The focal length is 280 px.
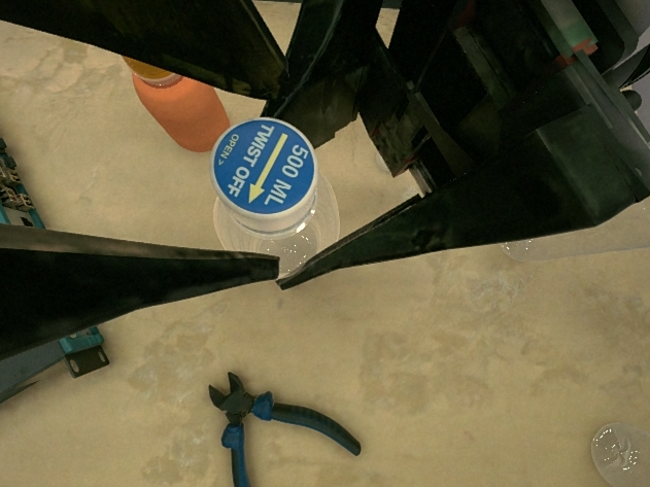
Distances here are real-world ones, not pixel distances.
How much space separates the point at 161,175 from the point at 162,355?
18.5 centimetres

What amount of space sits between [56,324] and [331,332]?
27.5 cm

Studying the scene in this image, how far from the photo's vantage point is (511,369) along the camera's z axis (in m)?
0.295

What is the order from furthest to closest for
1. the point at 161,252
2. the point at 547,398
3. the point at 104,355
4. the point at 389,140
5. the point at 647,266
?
the point at 647,266
the point at 547,398
the point at 104,355
the point at 389,140
the point at 161,252

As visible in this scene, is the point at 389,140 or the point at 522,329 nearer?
the point at 389,140

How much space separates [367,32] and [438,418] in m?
0.330

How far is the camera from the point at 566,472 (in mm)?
283

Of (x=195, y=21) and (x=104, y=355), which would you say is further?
(x=104, y=355)

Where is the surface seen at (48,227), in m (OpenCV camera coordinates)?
(-0.277, -0.016, 0.282)

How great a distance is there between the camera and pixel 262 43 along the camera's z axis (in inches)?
2.63

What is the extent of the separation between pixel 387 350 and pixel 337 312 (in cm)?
6.6

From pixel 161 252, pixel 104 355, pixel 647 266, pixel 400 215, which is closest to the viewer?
pixel 161 252

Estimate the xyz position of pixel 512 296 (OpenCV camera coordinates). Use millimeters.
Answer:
(212, 59, 308)

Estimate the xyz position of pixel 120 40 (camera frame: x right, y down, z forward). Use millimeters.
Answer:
(-49, -48, 66)

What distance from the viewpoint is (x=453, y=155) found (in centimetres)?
9.6

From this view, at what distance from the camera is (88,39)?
0.216 ft

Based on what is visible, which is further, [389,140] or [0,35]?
[0,35]

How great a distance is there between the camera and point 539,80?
0.195 feet

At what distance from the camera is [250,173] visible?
0.073 m

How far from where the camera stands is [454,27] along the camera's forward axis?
0.240 feet

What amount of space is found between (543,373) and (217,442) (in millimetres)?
344

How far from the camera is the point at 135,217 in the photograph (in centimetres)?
28.9

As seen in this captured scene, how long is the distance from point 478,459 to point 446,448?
0.035 metres
